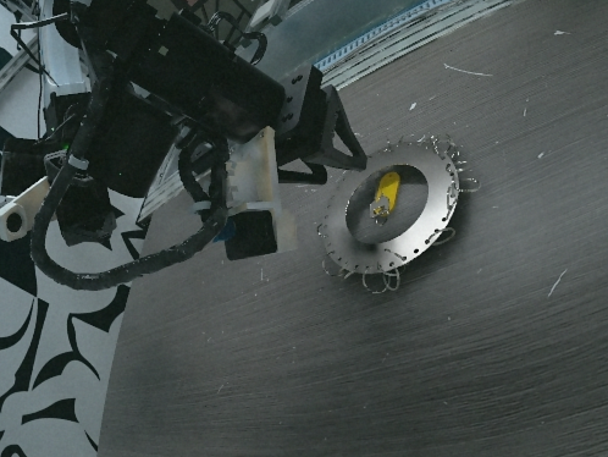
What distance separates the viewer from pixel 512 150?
30.8 centimetres

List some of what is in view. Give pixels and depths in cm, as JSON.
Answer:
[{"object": "flat metal ring", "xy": [341, 243], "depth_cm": 36.2}]

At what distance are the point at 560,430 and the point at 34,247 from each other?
1.143ft

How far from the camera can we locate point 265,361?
0.380 m

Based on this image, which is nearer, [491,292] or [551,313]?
[551,313]

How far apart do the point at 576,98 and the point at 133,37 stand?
1.166 feet

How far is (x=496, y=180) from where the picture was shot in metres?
0.305

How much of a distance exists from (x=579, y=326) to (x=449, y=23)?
17.11 inches

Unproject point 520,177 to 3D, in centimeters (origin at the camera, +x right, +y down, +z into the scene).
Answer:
(17.6, -4.2, 29.0)

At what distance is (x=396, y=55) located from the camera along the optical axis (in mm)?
507

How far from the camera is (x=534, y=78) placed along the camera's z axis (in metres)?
0.329

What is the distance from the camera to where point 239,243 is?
0.897ft

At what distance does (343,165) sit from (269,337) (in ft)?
0.617

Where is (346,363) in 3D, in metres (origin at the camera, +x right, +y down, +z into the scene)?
(0.033, 0.112, 0.316)

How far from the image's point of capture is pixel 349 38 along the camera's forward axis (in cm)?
63.1

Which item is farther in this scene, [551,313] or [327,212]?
[327,212]

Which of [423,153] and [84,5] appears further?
[423,153]

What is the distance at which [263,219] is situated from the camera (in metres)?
0.278
